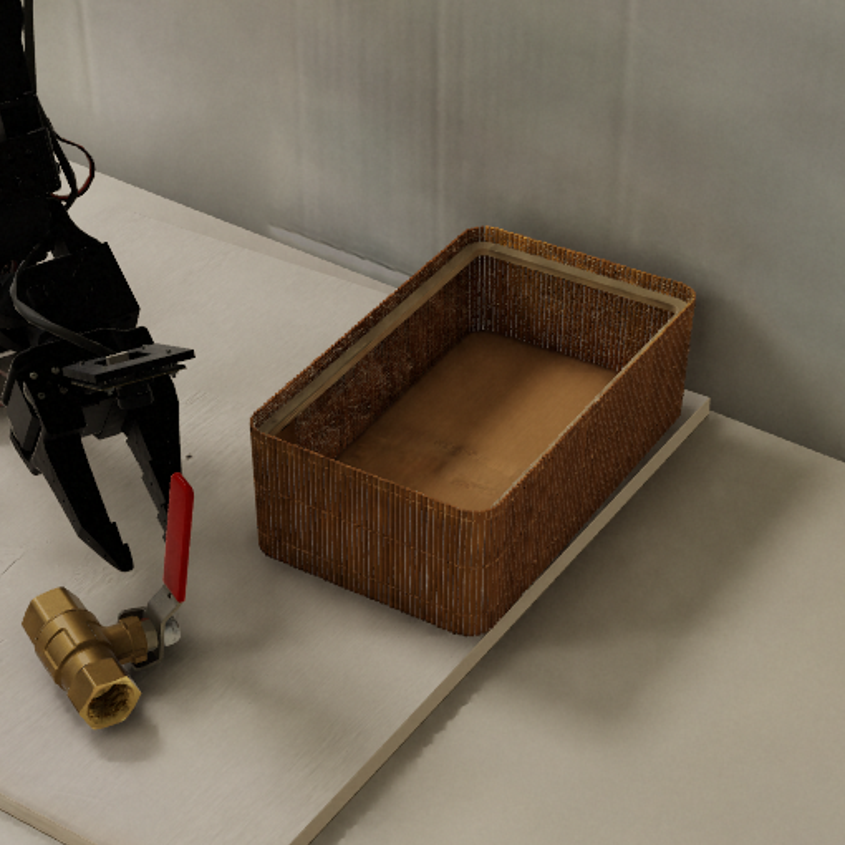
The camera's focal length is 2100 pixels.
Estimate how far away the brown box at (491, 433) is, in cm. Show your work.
Physical span: about 13.9 cm
Endpoints: (361, 318), (589, 520)
Apparent span = sqrt((589 - 361)^2 + (520 - 318)^2) = 305 px
Distance = focal length * physical span / apparent span = 2100 * 13.9 / 305 = 95.7 cm
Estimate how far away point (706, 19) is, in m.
0.923
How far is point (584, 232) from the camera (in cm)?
102.9
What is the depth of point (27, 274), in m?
0.918
